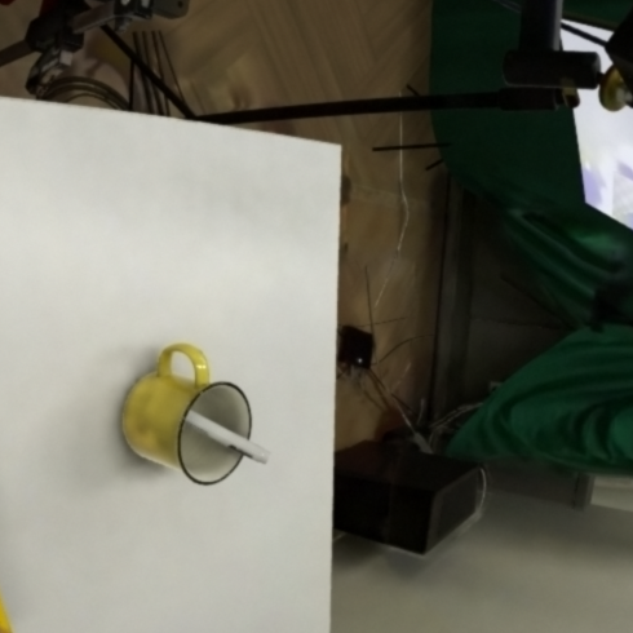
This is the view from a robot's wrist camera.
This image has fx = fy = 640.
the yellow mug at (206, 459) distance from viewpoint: 60.3 cm.
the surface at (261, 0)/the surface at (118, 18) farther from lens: The surface at (261, 0).
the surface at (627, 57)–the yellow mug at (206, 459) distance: 49.8 cm.
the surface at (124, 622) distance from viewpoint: 60.3 cm.
